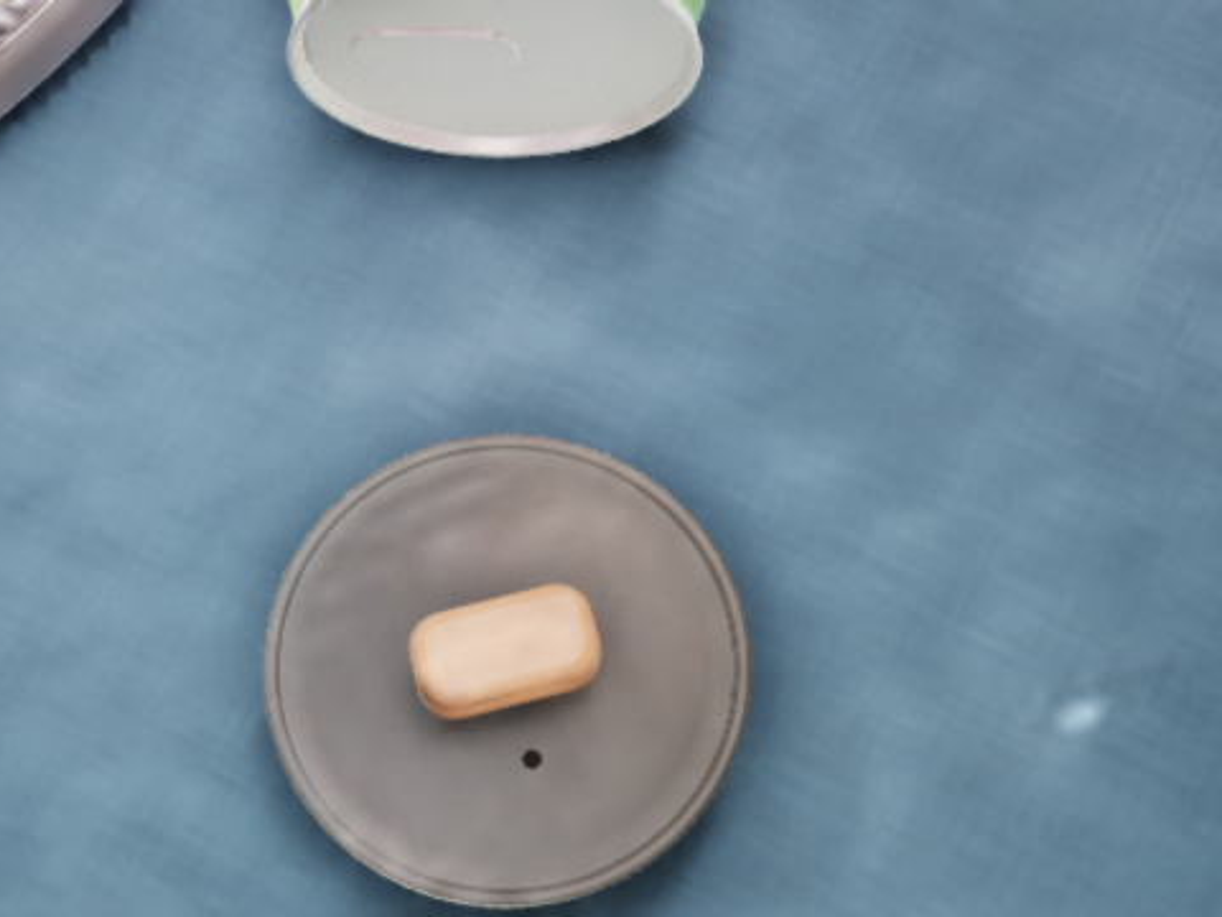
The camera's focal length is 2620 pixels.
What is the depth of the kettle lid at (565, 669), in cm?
31.1
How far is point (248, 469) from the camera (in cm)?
33.7
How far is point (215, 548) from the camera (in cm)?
33.3
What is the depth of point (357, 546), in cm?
31.8
